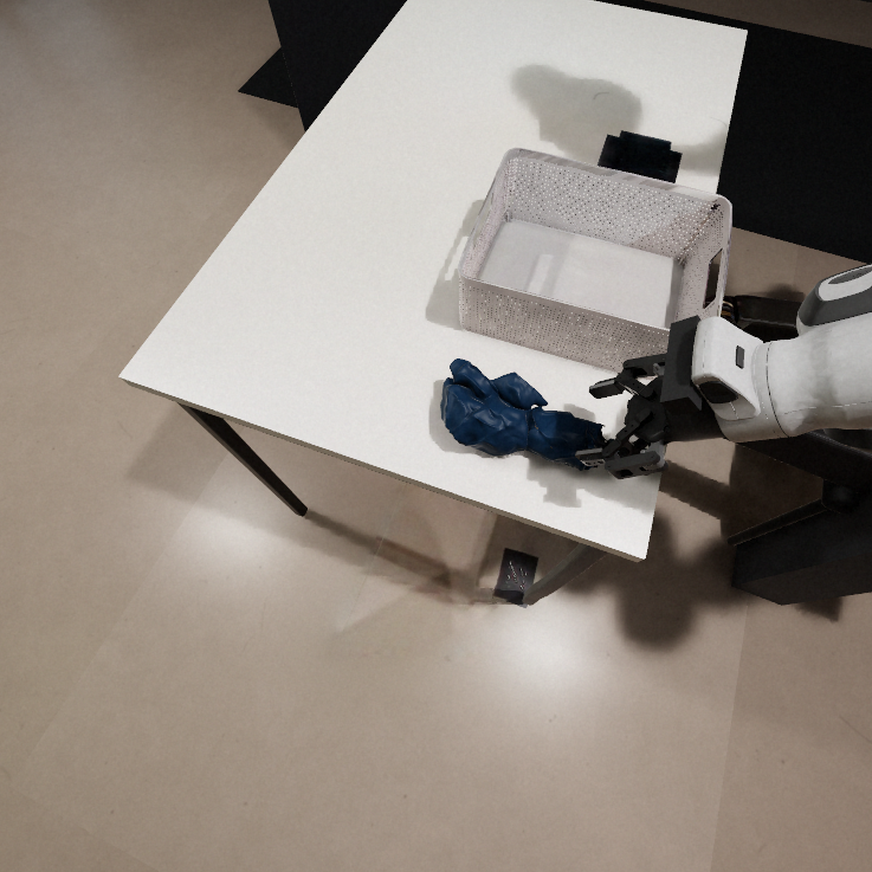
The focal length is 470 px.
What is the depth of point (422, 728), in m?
1.178
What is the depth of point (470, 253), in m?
0.684
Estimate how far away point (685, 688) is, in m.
1.219
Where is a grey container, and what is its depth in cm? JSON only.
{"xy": [555, 312], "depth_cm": 63.7}
